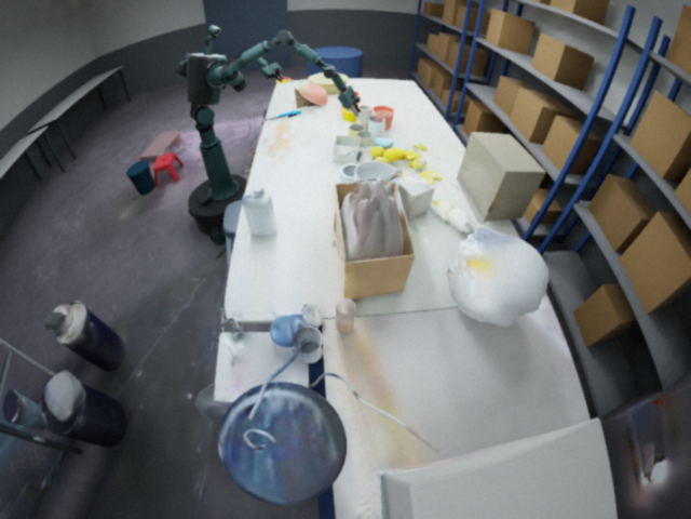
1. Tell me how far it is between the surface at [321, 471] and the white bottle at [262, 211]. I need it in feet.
The direct distance between the surface at [321, 471] and the white bottle at [262, 211] works out to 2.8 ft.
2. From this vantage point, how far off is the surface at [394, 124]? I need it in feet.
Judging by eye, the surface at [394, 124] is 5.7 ft from the camera.
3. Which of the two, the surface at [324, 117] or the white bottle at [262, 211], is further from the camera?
Checking the surface at [324, 117] against the white bottle at [262, 211], the farther from the camera turns out to be the surface at [324, 117].
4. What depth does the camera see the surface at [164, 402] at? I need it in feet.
The camera is separated from the surface at [164, 402] by 4.6 ft.
